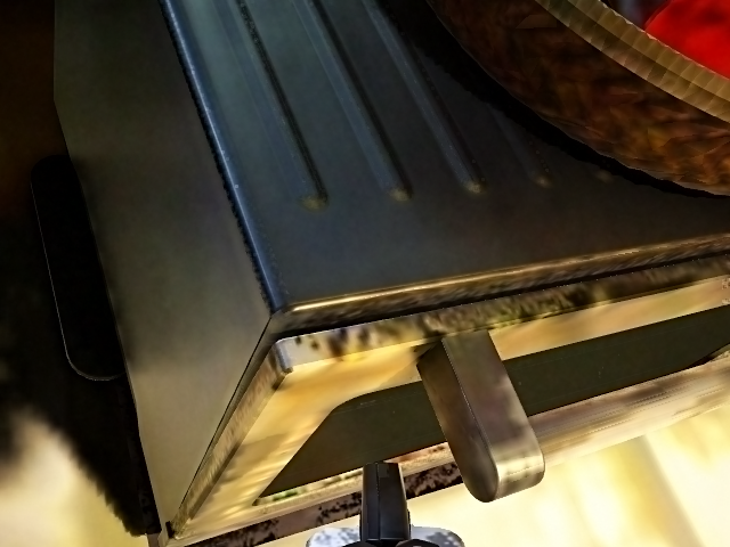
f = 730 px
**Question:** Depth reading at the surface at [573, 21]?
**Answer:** Roughly 8.2 inches.

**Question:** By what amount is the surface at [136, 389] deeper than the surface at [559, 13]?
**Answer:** Something like 6.1 inches.

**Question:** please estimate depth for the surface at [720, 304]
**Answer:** Its depth is about 11.6 inches.

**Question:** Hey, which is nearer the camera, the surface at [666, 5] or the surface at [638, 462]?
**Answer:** That's the surface at [666, 5].

